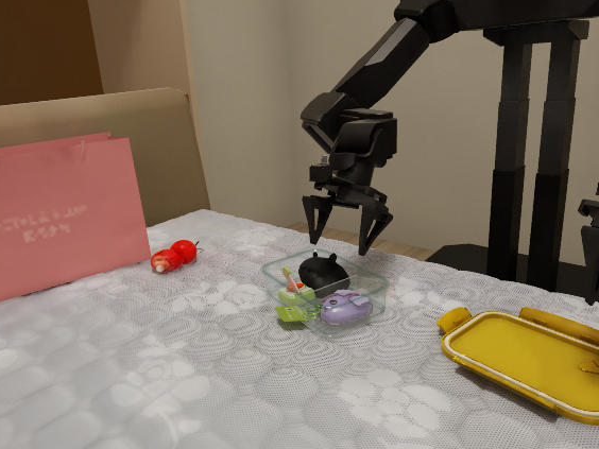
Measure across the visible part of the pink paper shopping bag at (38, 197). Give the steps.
Physical size ≈ 28.7 cm
Edge pixels: (27, 144), (57, 285)
Size in the image = √((57 - 27)² + (285 - 144)²) = 144 px
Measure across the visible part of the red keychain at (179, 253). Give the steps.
Physical size ≈ 9.8 cm
Edge pixels: (150, 266), (196, 246)
Size in the image = √((196 - 150)² + (266 - 246)²) = 50 px
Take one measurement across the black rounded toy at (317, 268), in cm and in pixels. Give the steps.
Physical size ≈ 6.6 cm
Edge pixels: (299, 276), (336, 262)
Size in the image = √((336 - 299)² + (276 - 262)²) = 40 px
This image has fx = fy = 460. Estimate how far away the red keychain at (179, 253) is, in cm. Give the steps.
Distance = focal length · physical size / size in the image = 460 · 9.8 / 50 = 90.2 cm
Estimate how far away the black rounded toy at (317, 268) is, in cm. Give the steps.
Distance = focal length · physical size / size in the image = 460 · 6.6 / 40 = 75.9 cm
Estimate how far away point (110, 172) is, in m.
0.904
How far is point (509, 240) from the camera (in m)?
1.156
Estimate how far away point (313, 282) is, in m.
0.738
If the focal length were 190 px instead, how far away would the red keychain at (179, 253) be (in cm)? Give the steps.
Distance = focal length · physical size / size in the image = 190 · 9.8 / 50 = 37.2 cm
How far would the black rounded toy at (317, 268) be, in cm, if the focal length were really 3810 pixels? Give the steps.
Distance = focal length · physical size / size in the image = 3810 · 6.6 / 40 = 628.6 cm
